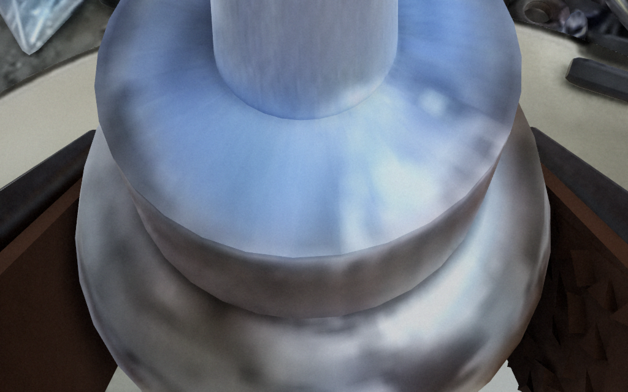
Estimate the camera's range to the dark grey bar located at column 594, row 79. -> 0.181 m.
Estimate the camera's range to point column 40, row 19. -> 0.214 m.
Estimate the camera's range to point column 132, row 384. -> 0.161 m.
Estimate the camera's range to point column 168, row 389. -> 0.050 m.
